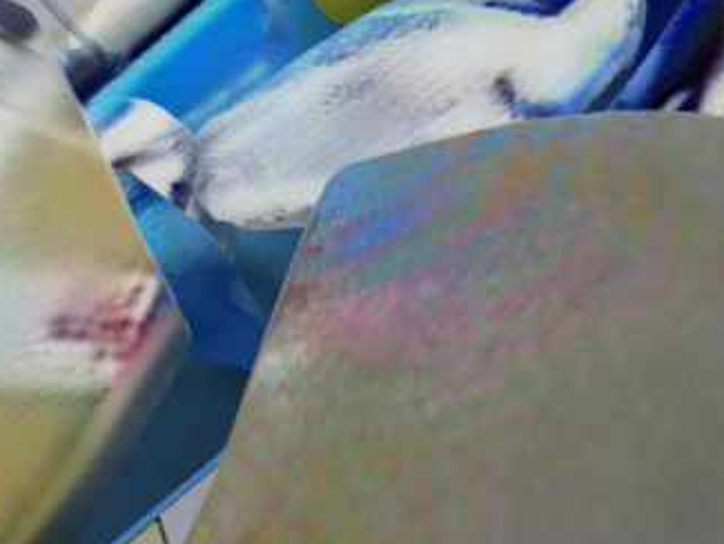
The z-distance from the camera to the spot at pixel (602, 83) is 0.270 m.
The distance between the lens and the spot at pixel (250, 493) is 0.158 m.
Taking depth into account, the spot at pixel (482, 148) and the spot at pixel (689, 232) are 0.060 m apart.
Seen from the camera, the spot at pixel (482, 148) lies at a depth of 0.174 m.
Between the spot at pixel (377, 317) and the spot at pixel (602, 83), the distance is 0.160 m.
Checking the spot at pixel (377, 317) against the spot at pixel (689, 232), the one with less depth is the spot at pixel (689, 232).
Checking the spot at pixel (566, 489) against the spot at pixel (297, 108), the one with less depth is the spot at pixel (566, 489).
